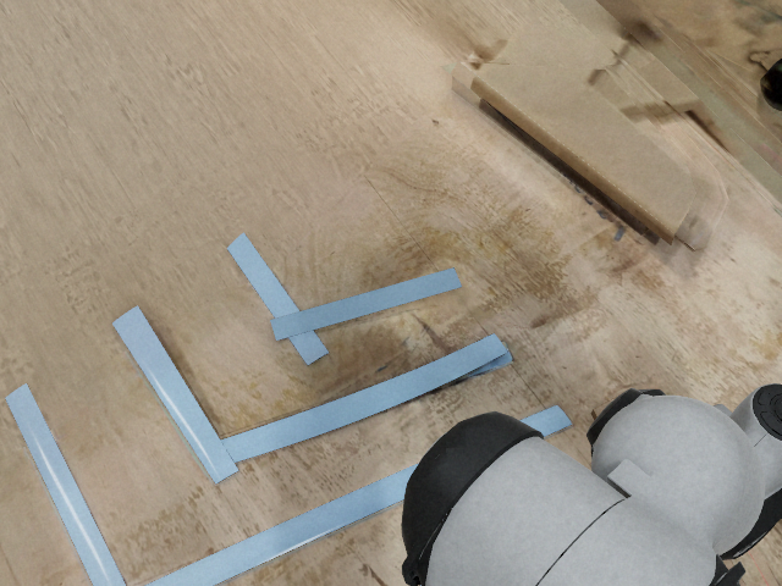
* **larger camera distance the light-brown board seen at [561, 108] or the long light-blue strip seen at [268, 442]:** The light-brown board.
* **the light-brown board seen at [561, 108] measured width:** 0.17 m.
* **Distance (the short light-blue strip seen at [395, 296], the long light-blue strip seen at [268, 442]):** 0.28 m.
